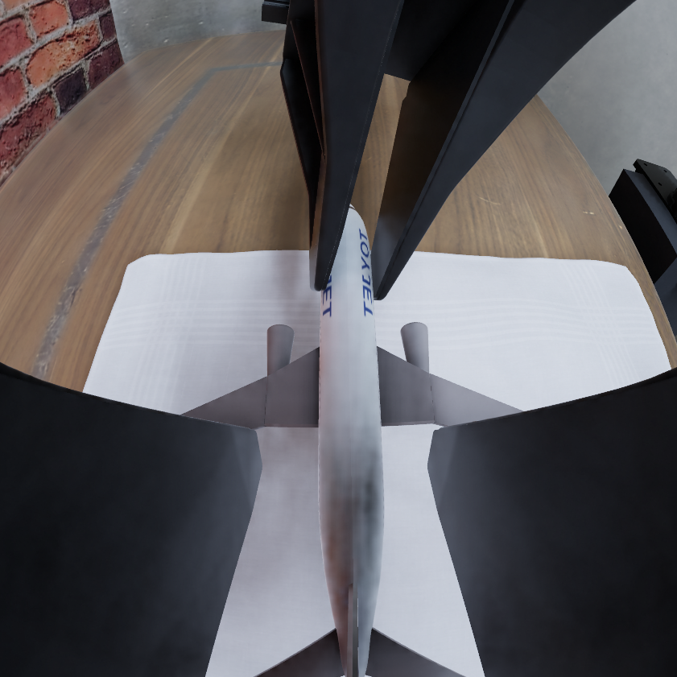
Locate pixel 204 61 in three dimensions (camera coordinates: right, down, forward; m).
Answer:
(-0.222, -0.451, 0.479)

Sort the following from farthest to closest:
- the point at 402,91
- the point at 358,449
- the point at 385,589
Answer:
the point at 402,91 > the point at 385,589 > the point at 358,449

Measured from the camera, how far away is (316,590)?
0.151 m

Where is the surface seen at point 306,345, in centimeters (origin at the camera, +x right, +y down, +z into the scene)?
(-1.8, 0.4, 21.5)

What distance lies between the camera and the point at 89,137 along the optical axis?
14.60 inches

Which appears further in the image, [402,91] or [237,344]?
[402,91]

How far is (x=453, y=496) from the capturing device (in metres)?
0.062

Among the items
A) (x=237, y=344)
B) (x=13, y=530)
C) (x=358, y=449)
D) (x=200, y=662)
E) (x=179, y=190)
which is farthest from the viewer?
(x=179, y=190)

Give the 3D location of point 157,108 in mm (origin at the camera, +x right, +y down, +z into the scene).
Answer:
(-238, -297, 392)

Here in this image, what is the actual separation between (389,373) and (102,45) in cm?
78.0

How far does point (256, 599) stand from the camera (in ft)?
0.485

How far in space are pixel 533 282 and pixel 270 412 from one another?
0.209 metres

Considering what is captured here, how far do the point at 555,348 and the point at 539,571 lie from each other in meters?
0.203

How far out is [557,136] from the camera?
349mm

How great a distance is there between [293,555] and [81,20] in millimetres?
775

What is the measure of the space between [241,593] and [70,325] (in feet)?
0.691

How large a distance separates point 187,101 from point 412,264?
0.385 meters

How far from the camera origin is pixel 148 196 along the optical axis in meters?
0.293

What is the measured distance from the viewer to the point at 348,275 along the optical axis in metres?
0.101

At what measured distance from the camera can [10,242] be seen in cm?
27.8

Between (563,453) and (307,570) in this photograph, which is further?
(307,570)

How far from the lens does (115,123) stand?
382 millimetres

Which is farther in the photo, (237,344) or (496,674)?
(237,344)
